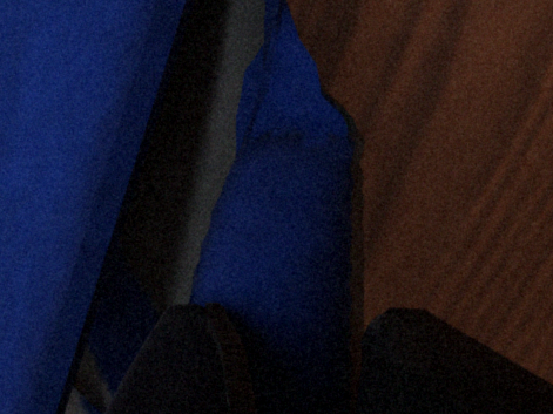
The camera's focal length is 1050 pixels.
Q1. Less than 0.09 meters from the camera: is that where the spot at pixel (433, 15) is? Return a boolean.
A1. False

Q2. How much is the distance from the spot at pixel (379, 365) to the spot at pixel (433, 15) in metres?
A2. 0.120 meters.

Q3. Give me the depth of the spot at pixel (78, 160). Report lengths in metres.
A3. 0.095 meters.

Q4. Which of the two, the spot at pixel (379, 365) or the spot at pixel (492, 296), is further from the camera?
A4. The spot at pixel (492, 296).

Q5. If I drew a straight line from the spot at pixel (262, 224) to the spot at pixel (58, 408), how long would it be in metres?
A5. 0.027 meters.

